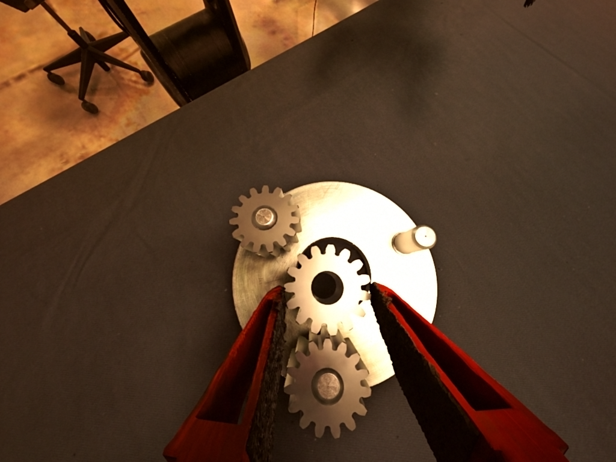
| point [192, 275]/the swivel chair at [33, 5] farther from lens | the swivel chair at [33, 5] |
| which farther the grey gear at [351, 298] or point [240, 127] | point [240, 127] |
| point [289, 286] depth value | 3.6 inches |
